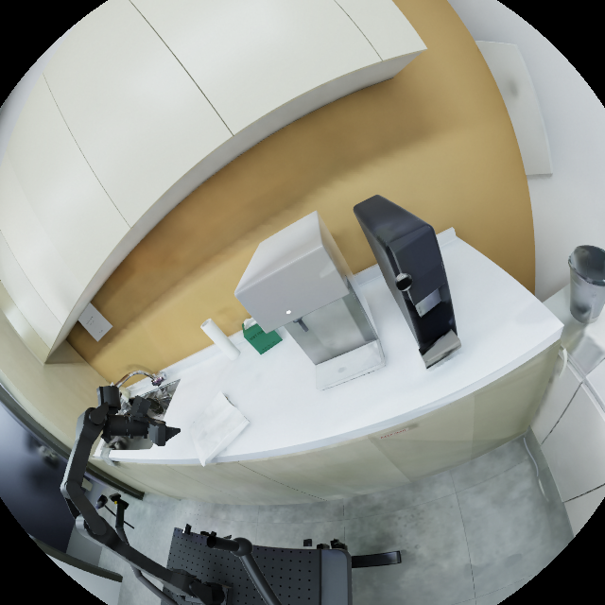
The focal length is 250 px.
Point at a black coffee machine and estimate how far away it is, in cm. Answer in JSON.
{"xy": [385, 223], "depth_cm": 49.7}
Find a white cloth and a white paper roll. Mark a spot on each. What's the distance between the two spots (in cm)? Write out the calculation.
White cloth: pixel (227, 419), depth ≈ 78.1 cm
White paper roll: pixel (209, 326), depth ≈ 99.6 cm
Gap across the image ≈ 33.6 cm
Depth gap = 99.6 − 78.1 = 21.5 cm
Total distance = √(gap across the image² + depth gap²) = √(33.6² + 21.5²) = 39.9 cm
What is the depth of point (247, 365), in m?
1.00
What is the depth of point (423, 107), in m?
0.62
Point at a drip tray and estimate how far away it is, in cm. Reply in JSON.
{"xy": [349, 366], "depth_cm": 67.1}
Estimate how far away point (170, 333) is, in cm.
119.8
